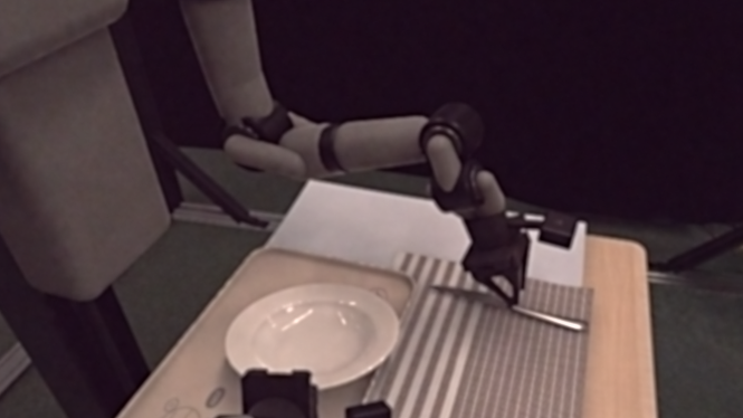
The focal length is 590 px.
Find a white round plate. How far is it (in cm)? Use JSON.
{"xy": [275, 334], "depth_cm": 76.2}
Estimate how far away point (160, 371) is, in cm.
73.0
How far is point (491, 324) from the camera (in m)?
0.82
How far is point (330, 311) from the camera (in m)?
0.80
